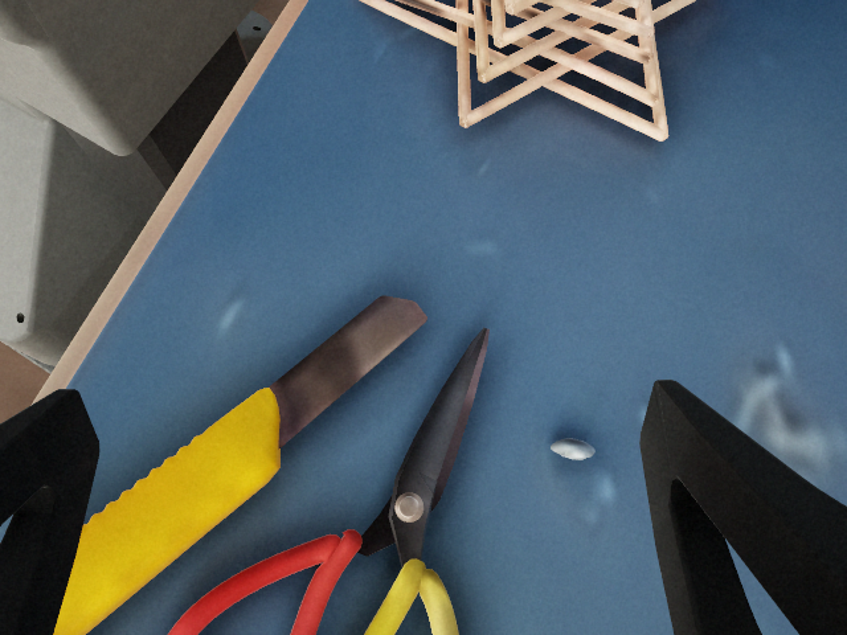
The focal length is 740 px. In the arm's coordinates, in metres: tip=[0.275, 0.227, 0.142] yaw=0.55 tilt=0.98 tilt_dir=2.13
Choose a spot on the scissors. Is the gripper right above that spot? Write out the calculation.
Scissors: pixel (425, 458)
Going straight down, the gripper lands at: (397, 483)
Offset right in the image ≈ 0.009 m
Offset up in the image ≈ 0.007 m
Image right, in the arm's axes = (cos(yaw), sin(yaw)) = (cos(0.55), sin(0.55)) = (0.853, 0.523)
Image up, in the arm's axes = (-sin(yaw), cos(yaw)) = (-0.523, 0.853)
Move = offset right × image right + offset up × image up = 0.009 × (0.853, 0.523) + 0.007 × (-0.523, 0.853) = (0.004, 0.011) m
New position = tip + move = (0.275, 0.227) + (0.004, 0.011) = (0.279, 0.238) m
Length of the move = √(0.004² + 0.011²) = 0.012 m
Lined up (within 0.02 m)? 0.012 < 0.02, so yes
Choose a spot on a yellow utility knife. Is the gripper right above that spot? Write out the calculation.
Yellow utility knife: pixel (205, 480)
Going straight down, the gripper lands at: (397, 483)
Offset right in the image ≈ -0.058 m
Offset up in the image ≈ -0.001 m
Image right, in the arm's axes = (cos(yaw), sin(yaw)) = (cos(0.55), sin(0.55)) = (0.853, 0.523)
Image up, in the arm's axes = (-sin(yaw), cos(yaw)) = (-0.523, 0.853)
Move = offset right × image right + offset up × image up = -0.058 × (0.853, 0.523) + (-0.001) × (-0.523, 0.853) = (-0.049, -0.031) m
New position = tip + move = (0.275, 0.227) + (-0.049, -0.031) = (0.226, 0.196) m
Length of the move = √((-0.049)² + (-0.031)²) = 0.058 m
Lined up (within 0.02 m)? 0.058 ≥ 0.02, so no
